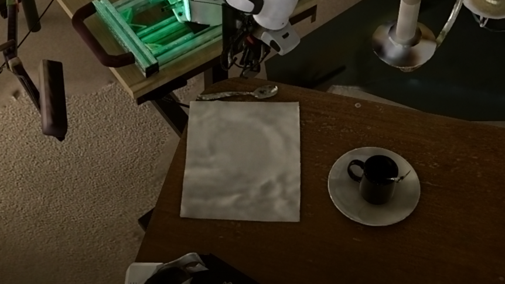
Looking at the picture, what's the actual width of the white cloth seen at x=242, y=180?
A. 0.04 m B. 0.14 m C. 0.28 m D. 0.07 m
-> C. 0.28 m
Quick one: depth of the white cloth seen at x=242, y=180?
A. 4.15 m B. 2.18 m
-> B. 2.18 m
